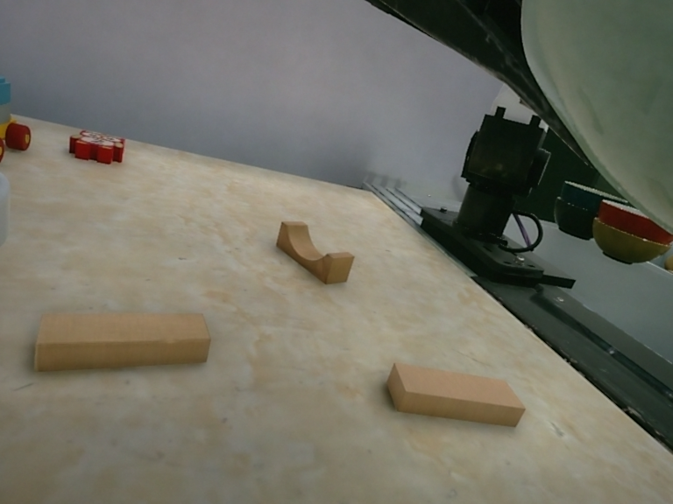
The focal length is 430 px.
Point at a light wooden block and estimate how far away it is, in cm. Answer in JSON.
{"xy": [133, 347], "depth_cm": 20.9}
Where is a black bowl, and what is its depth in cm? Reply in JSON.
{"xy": [564, 218], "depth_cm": 86.9}
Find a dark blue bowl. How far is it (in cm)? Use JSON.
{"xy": [584, 197], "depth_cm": 83.4}
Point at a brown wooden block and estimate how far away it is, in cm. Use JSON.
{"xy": [324, 268], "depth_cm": 36.2}
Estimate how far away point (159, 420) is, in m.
0.189
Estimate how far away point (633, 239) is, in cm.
71.7
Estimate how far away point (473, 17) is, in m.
0.143
